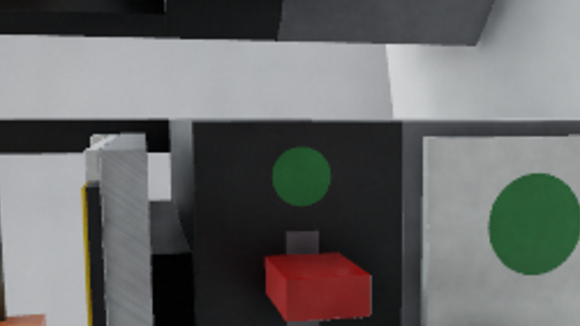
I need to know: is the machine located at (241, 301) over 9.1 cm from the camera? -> yep
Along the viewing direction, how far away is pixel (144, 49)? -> 54.5 cm
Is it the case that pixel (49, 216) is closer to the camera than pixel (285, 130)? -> nope
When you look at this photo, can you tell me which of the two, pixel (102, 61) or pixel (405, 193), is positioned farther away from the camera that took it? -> pixel (102, 61)
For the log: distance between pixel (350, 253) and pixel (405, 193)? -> 2.0 cm
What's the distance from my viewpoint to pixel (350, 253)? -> 19.1 cm
